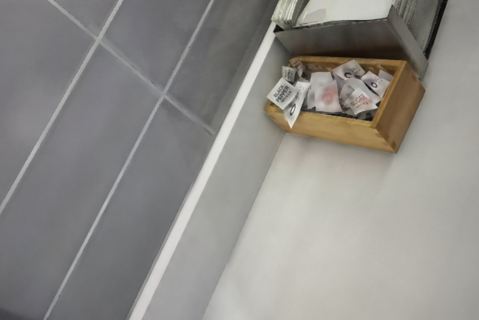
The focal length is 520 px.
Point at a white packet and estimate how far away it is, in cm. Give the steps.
Location: (326, 93)
Edges: (314, 99), (338, 95)
Span in the image = sqrt((338 - 314)^2 + (99 - 95)^2) = 24 px
Physical span ≈ 3.1 cm
Distance from the camera = focal length * physical span / span in the image = 520 * 3.1 / 24 = 67.2 cm
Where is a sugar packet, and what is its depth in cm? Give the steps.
Location: (356, 99)
Edges: (352, 111), (368, 97)
Span in the image = sqrt((368 - 352)^2 + (111 - 97)^2) = 21 px
Physical span ≈ 2.4 cm
Distance from the camera = focal length * physical span / span in the image = 520 * 2.4 / 21 = 59.4 cm
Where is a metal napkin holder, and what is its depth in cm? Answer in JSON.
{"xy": [382, 35], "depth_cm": 59.2}
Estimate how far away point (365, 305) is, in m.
0.54
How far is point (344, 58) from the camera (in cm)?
64.7
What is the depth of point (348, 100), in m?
0.62
